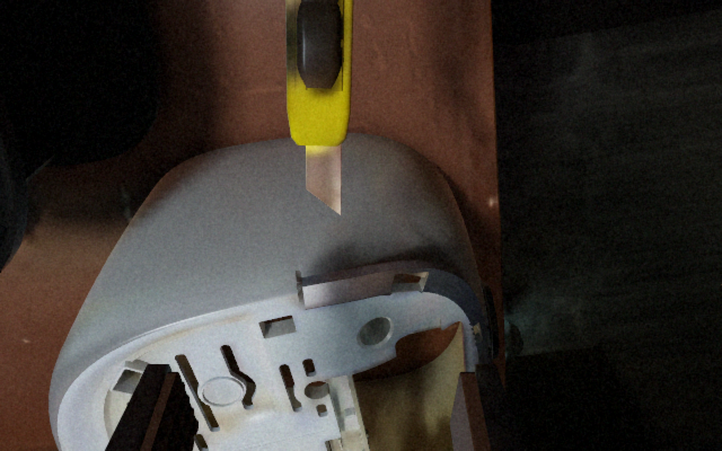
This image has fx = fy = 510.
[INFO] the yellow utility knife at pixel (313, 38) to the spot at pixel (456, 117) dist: 18.9 centimeters.
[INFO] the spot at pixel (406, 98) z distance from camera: 28.5 centimeters.
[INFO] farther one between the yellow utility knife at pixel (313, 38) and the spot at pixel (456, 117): The spot at pixel (456, 117).
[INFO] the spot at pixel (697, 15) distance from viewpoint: 89.2 centimeters.
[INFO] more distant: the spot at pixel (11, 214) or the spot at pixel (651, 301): The spot at pixel (651, 301).
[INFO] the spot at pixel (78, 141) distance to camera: 28.0 centimeters.
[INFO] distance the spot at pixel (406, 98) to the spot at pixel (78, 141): 18.3 centimeters.
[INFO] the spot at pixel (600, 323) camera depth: 127.6 centimeters.
